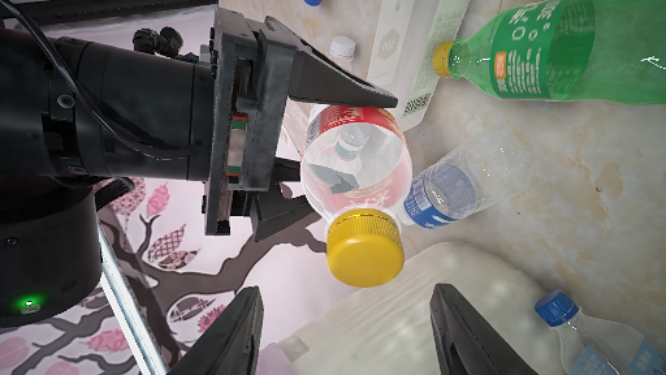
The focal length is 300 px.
The horizontal offset in the image from the tool tip to the clear plastic bottle seen at (450,193) is 10 centimeters right.
The along-axis distance from the fingertips to the clear plastic bottle seen at (450,193) works out to 16 centimeters.
To reach pixel (24,137), the hand has to go left.
The horizontal offset in the image from the tool tip to pixel (648,302) is 24 centimeters right.
To grasp pixel (271,65), the jaws have to slide left.
